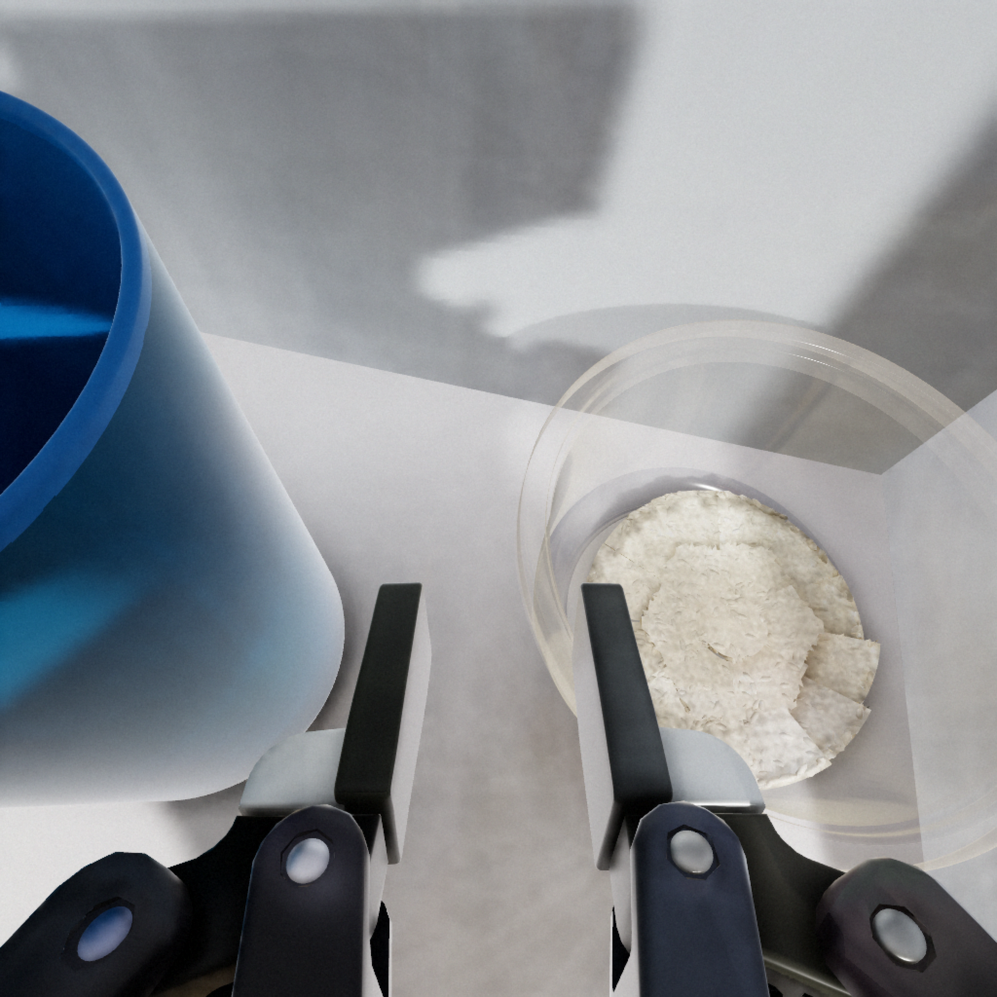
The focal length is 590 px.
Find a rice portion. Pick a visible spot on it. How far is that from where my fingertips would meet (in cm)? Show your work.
Where the fingertips would meet: pixel (493, 618), depth ≈ 10.7 cm
Rice portion: pixel (653, 536), depth ≈ 21.7 cm
Ahead = object depth − fingertip depth = 21.7 − 10.7 = 11.0 cm
Right of the fingertips ≈ 5.7 cm
Down from the fingertips ≈ -0.8 cm
Total distance = √(ahead² + right² + down²) = √(11.0² + 5.7² + (-0.8)²) = 12.4 cm
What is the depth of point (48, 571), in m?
0.06
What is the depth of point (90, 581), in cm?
6.7
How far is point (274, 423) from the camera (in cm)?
23.4
